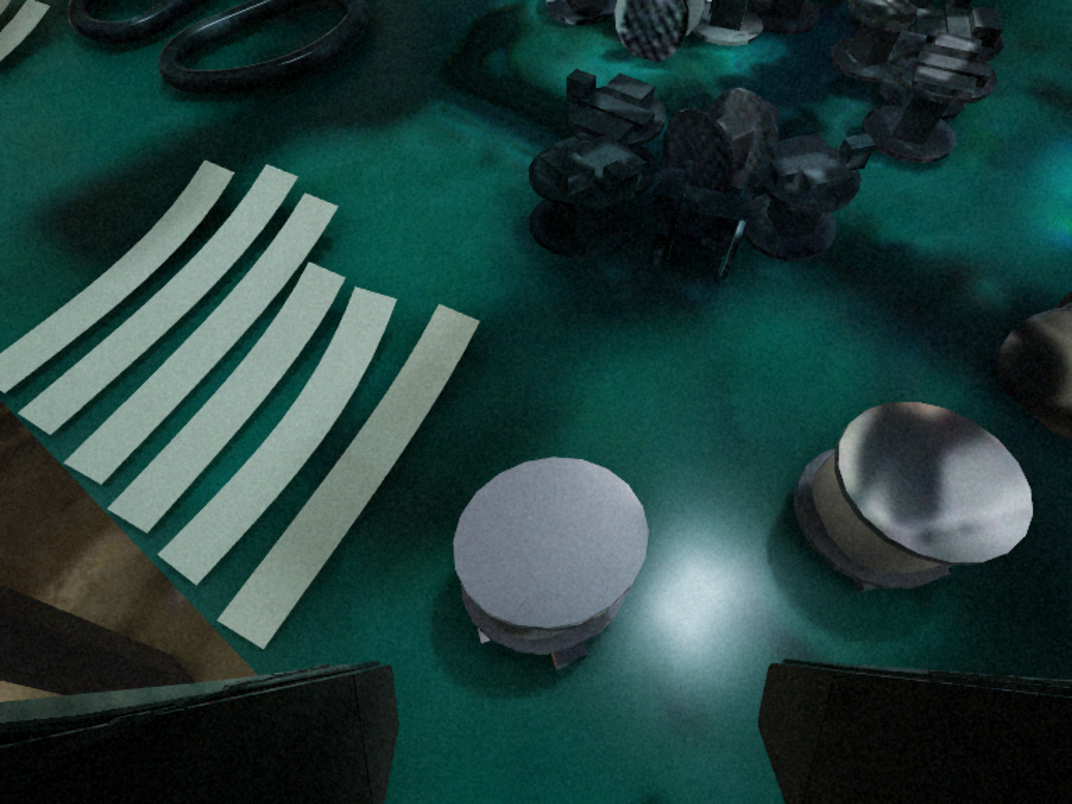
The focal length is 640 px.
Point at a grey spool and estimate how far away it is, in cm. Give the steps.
Position in the image: (566, 547)
Edges: (516, 651), (577, 459)
Span in pixels = sqrt((577 - 516)^2 + (651 - 459)^2) = 201 px
Real span: about 3.9 cm
Depth = focal length * real span / span in pixels = 640 * 3.9 / 201 = 12.4 cm
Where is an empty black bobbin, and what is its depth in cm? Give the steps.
Position in the image: (679, 210)
Edges: (652, 211), (743, 227)
Span in pixels = sqrt((743 - 652)^2 + (227 - 211)^2) = 92 px
Real span: about 2.5 cm
Depth = focal length * real span / span in pixels = 640 * 2.5 / 92 = 17.4 cm
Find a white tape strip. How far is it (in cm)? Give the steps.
Position in the image: (293, 447)
Edges: (183, 575), (388, 296)
Span in pixels = sqrt((388 - 183)^2 + (575 - 296)^2) = 346 px
Real span: about 8.0 cm
Depth = focal length * real span / span in pixels = 640 * 8.0 / 346 = 14.8 cm
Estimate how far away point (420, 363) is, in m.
0.16
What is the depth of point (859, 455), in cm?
12.2
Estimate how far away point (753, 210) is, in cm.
19.6
